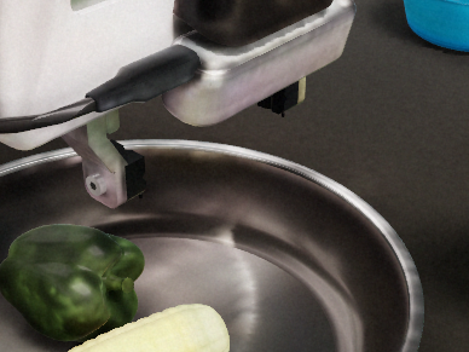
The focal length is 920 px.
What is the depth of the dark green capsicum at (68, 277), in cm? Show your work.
Actual size ≈ 5.0 cm
Edges: (59, 340), (77, 225)
Apparent size = sqrt((77 - 59)^2 + (340 - 225)^2) = 116 px
Depth = focal length * actual size / apparent size = 920 * 5.0 / 116 = 39.7 cm
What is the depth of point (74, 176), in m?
0.473
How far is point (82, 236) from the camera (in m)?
0.393
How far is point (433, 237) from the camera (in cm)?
50.6
